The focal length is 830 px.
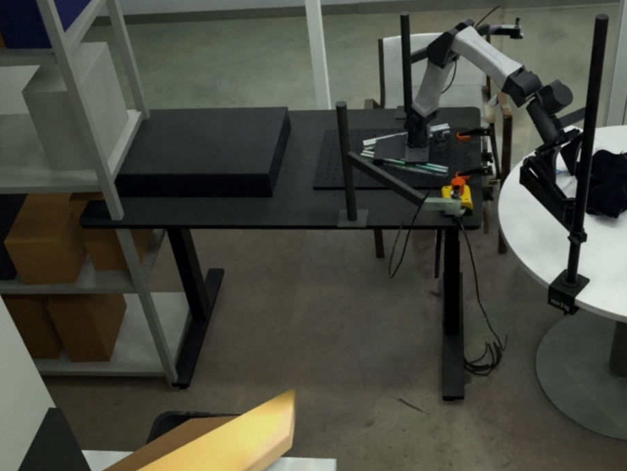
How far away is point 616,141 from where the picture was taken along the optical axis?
2700 millimetres

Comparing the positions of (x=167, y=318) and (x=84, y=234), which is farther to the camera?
(x=167, y=318)

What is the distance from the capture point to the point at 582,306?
86.58 inches

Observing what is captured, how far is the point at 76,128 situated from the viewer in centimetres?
238.4

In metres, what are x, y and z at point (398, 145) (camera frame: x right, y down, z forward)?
(0.260, -0.275, 2.548)

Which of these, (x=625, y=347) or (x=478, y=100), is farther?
(x=478, y=100)

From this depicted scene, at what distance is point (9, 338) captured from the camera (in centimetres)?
187.0

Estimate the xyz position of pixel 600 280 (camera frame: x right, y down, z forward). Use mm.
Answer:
(771, 120, 2239)

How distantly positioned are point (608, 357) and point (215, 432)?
5.302 ft

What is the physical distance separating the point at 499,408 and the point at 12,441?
1.61m

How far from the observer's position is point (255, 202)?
97.42 inches

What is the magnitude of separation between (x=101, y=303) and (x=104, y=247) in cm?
34.4

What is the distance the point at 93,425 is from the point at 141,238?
0.71 meters

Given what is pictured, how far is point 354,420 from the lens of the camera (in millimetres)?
2836

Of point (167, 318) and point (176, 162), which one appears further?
point (167, 318)

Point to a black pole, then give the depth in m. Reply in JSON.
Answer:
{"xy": [587, 150], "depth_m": 1.950}

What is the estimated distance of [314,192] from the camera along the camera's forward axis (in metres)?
2.48

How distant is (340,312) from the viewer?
3228mm
